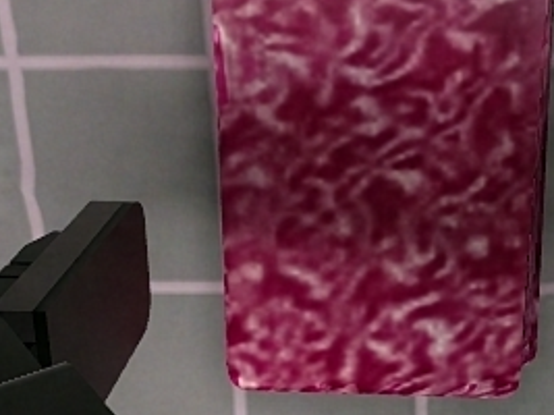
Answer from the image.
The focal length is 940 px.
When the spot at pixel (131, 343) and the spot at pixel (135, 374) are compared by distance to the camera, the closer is the spot at pixel (131, 343).
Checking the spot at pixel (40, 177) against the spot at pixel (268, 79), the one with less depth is the spot at pixel (268, 79).
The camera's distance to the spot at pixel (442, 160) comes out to 17cm.
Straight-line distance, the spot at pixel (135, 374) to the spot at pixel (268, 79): 8cm.
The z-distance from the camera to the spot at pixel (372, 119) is 17cm.
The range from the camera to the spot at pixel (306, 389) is 19cm.
